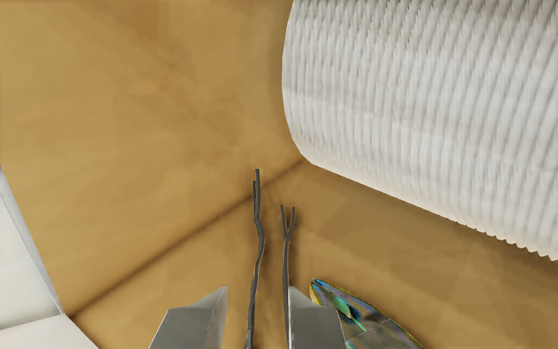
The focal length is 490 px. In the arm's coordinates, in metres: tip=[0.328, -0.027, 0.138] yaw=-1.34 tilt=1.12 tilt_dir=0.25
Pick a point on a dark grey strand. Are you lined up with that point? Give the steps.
Dark grey strand: pixel (285, 259)
Going straight down, the gripper lands: below the picture
Error right in the picture ≈ 0.008 m
Error up in the picture ≈ 0.113 m
Picture right, in the arm's axes = (cos(yaw), sin(yaw)) = (cos(-1.34), sin(-1.34)) = (0.229, -0.973)
Picture up, in the arm's axes = (-sin(yaw), cos(yaw)) = (0.973, 0.229)
Move = error right * picture right + error up * picture up = 0.008 * (0.229, -0.973) + 0.113 * (0.973, 0.229) = (0.112, 0.018) m
New position = tip + move = (0.328, -0.027) + (0.112, 0.018) = (0.440, -0.009) m
Distance to move = sqrt(0.112^2 + 0.018^2) = 0.113 m
Lined up (within 0.02 m)? 0.113 >= 0.02, so no
